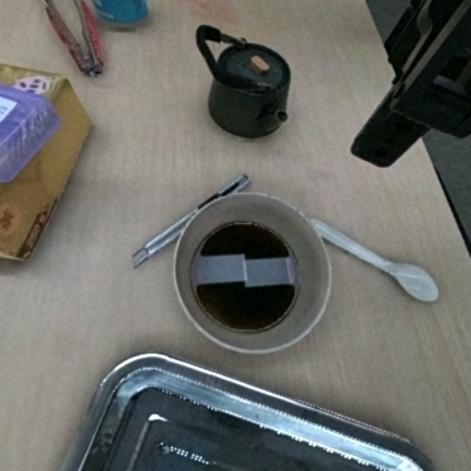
**Now determine: the black teapot @ [234, 96] or the plastic jar @ [120, 6], which is farther from the camera?**
The plastic jar.

**Tell me if the white bowl @ [242, 301] would slide into a 0.27 metres opening without touching the sides. Return a boolean.**
True

**Planning a pinch grasp: is the black teapot @ [234, 96] narrower than the 0.04 metres finger gap? Return a boolean.**
False

